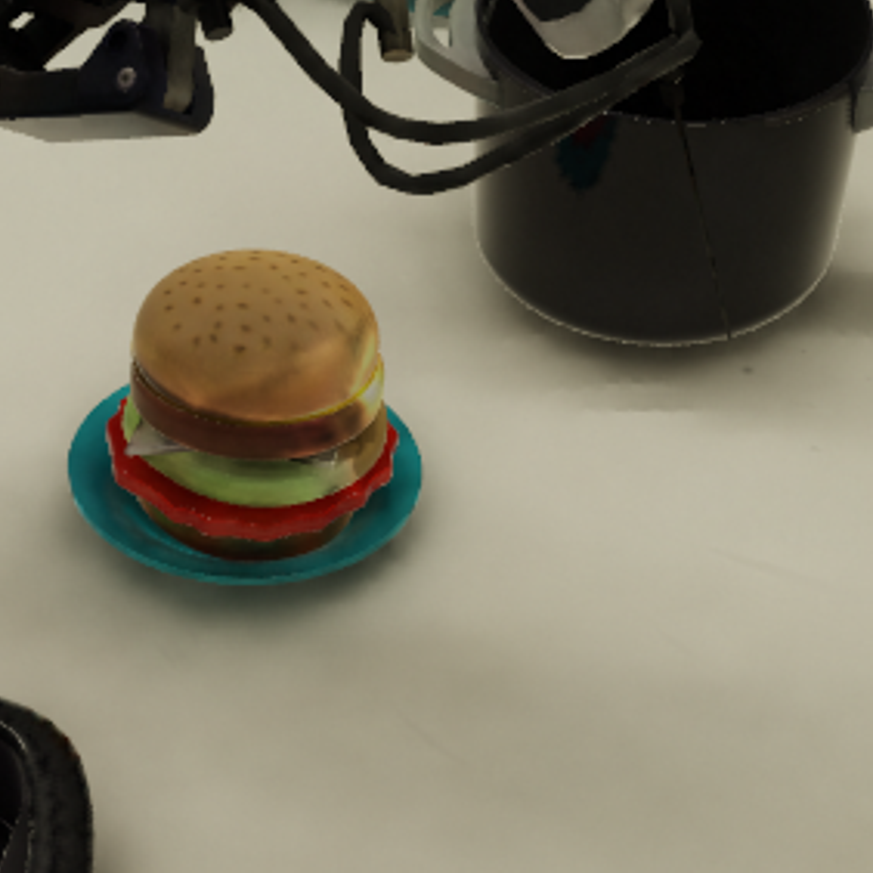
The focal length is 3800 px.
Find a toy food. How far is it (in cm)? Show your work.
Position in the image: (221, 314)
Edge pixels: (133, 334), (380, 334)
Span in pixels = 380 - 133 = 247 px
Physical span ~ 6.6 cm
Distance = focal length * physical span / span in pixels = 3800 * 6.6 / 247 = 101.5 cm
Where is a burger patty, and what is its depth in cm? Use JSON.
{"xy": [304, 434], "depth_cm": 100.6}
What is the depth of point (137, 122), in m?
0.918
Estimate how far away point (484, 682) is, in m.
1.006
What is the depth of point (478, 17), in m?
1.082
